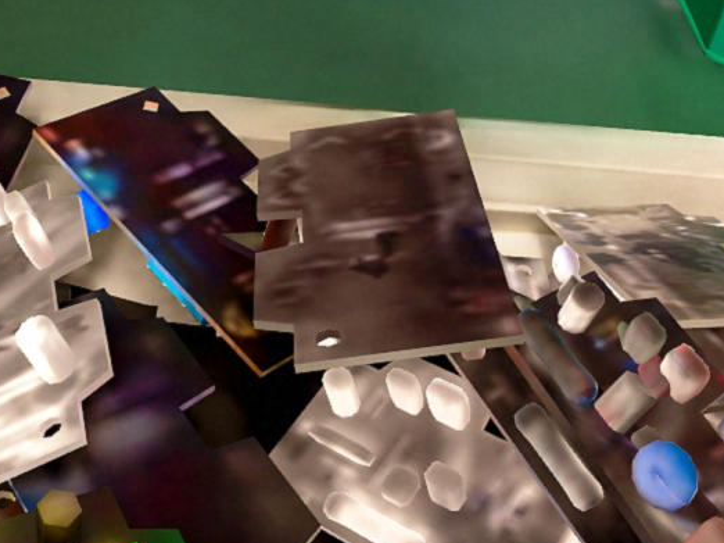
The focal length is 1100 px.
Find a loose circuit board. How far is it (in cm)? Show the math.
Location: (425, 232)
Edge pixels: (255, 263), (490, 230)
Size in pixels = √((490 - 255)² + (263 - 230)²) = 237 px
Physical size ≈ 4.0 cm
Distance = focal length · physical size / size in pixels = 1100 · 4.0 / 237 = 18.6 cm
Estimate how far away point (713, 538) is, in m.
0.15
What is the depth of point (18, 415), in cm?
18.3
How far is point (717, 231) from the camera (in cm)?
25.3
